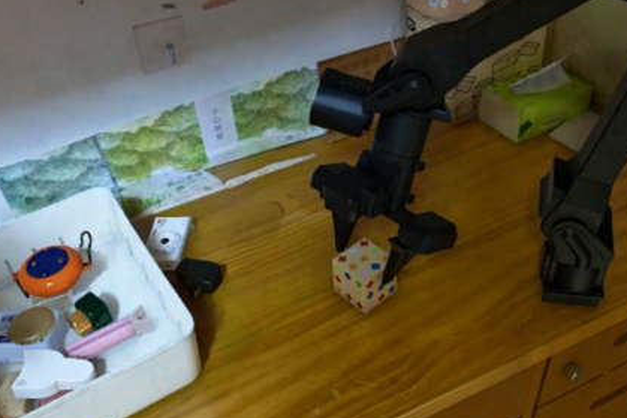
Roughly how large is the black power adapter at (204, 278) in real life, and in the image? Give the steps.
Real size ≈ 6.4 cm
Opposite edges: (175, 275), (222, 281)
Size in pixels = √((222 − 175)² + (281 − 275)²) = 47 px
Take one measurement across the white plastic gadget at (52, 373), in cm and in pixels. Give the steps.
Real size ≈ 8.3 cm
Opposite edges: (19, 373), (95, 373)
Size in pixels = 95 − 19 = 76 px
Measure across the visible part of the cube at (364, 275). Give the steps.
Real size ≈ 7.6 cm
Opposite edges: (345, 250), (383, 299)
Size in pixels = √((383 − 345)² + (299 − 250)²) = 62 px
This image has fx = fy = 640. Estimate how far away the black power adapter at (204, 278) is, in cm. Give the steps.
Depth = focal length × real size ÷ size in pixels = 640 × 6.4 ÷ 47 = 87.1 cm
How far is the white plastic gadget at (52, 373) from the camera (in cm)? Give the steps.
Depth = focal length × real size ÷ size in pixels = 640 × 8.3 ÷ 76 = 69.9 cm
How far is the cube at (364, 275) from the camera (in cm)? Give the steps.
Depth = focal length × real size ÷ size in pixels = 640 × 7.6 ÷ 62 = 78.5 cm
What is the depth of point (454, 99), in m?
1.04
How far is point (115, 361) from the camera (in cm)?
76.9
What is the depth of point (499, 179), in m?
0.95
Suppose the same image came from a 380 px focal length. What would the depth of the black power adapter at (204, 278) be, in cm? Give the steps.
Depth = focal length × real size ÷ size in pixels = 380 × 6.4 ÷ 47 = 51.7 cm
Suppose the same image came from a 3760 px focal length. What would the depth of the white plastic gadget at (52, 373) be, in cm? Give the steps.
Depth = focal length × real size ÷ size in pixels = 3760 × 8.3 ÷ 76 = 410.6 cm
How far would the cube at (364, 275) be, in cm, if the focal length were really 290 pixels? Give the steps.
Depth = focal length × real size ÷ size in pixels = 290 × 7.6 ÷ 62 = 35.5 cm
